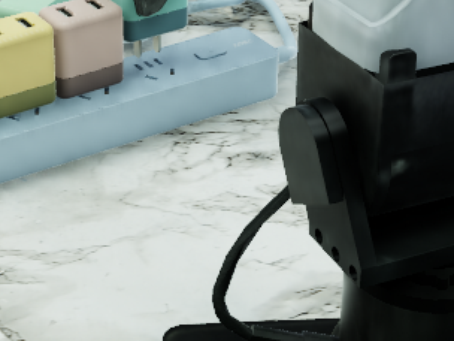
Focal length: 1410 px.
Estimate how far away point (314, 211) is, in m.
0.536
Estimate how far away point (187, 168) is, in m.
0.755
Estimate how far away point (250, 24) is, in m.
0.906
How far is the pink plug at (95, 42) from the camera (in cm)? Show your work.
Actual size: about 3.9 cm
Edges: (53, 52), (122, 37)
Apparent size = sqrt((122 - 53)^2 + (52 - 37)^2) = 71 px
Distance from the camera = focal length * actual size / apparent size = 1410 * 3.9 / 71 = 77.5 cm
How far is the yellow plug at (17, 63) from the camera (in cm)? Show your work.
Actual size: about 5.1 cm
Edges: (6, 16), (28, 110)
Apparent size = sqrt((28 - 6)^2 + (110 - 16)^2) = 97 px
Distance from the camera = focal length * actual size / apparent size = 1410 * 5.1 / 97 = 74.1 cm
